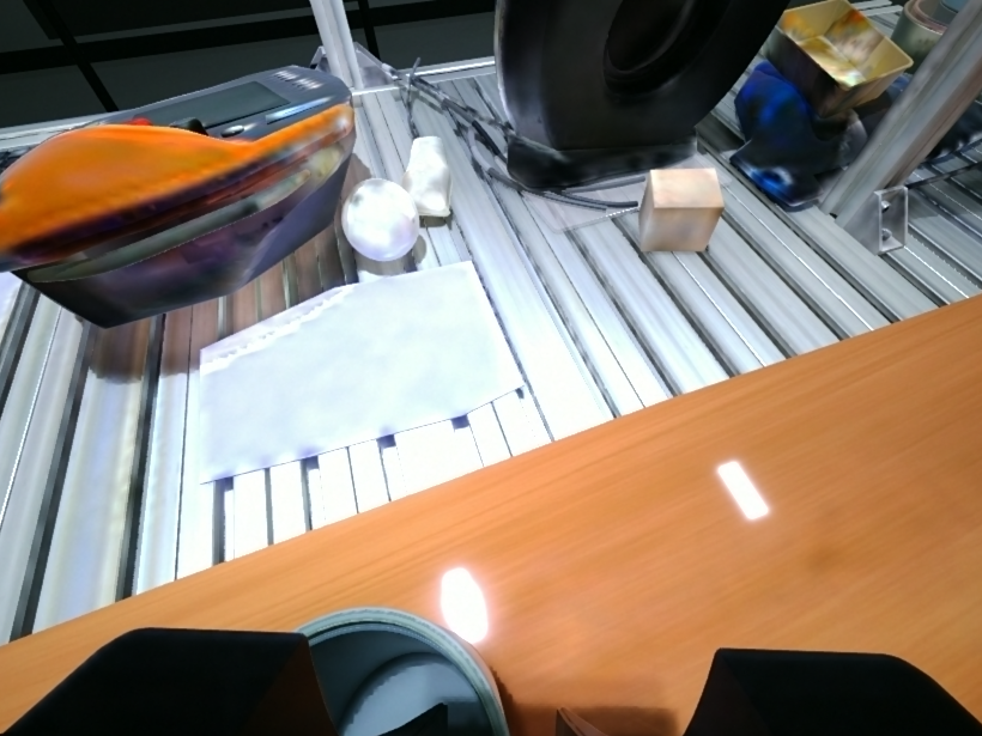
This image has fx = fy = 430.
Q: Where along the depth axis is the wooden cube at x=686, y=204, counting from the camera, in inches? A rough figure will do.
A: 12
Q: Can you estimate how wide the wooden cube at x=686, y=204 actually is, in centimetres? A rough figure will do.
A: 6
